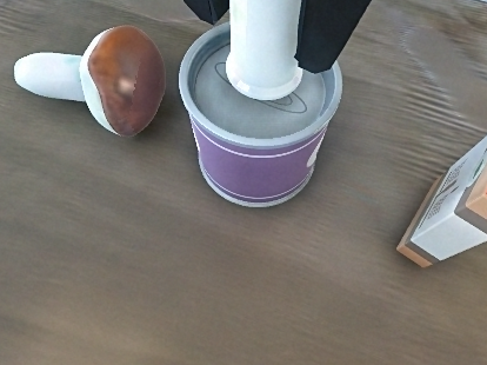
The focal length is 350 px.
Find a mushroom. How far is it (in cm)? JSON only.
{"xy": [129, 88], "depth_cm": 16.5}
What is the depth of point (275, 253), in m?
0.170
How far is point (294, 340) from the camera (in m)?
0.154
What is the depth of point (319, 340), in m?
0.154
